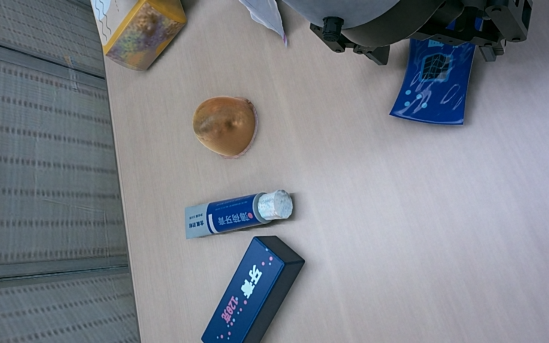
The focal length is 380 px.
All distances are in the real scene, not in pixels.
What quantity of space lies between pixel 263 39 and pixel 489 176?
0.311 metres

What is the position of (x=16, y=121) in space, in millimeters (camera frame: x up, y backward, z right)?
(105, -790, -536)

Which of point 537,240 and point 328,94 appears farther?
point 328,94

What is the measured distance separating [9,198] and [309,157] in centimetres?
65.4

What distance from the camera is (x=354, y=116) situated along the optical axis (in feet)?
1.310

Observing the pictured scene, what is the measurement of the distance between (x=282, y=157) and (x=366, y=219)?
0.414ft

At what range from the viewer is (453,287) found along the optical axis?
32.5 cm

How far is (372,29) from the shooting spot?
8.72 inches

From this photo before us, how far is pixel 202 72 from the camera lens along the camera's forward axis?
0.552 meters

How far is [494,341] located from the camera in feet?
0.993

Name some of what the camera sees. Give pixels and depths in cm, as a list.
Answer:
- golden-brown dome (230, 116): 45.3 cm
- dark blue toothpaste box (235, 309): 41.1 cm

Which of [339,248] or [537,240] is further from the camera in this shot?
[339,248]

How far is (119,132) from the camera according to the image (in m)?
0.667

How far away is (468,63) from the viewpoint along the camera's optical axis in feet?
1.058

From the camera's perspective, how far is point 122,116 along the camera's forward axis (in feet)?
2.191

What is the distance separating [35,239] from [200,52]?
0.536 meters

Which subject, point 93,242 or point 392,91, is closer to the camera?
point 392,91

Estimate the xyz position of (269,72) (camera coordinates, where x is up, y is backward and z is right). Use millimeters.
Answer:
(124, -476, -7)
